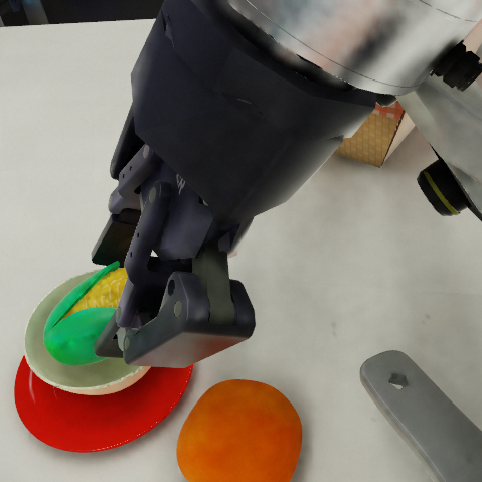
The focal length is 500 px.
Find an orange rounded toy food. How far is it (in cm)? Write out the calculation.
Position in the image: (228, 425)
Opposite edges: (180, 431), (301, 431)
Span in the image = 301 - 180 = 121 px
Physical span: about 5.6 cm
Depth = focal length * physical span / span in the image = 500 * 5.6 / 121 = 23.1 cm
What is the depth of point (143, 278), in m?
0.20
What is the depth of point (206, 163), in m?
0.15
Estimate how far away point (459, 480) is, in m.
0.17
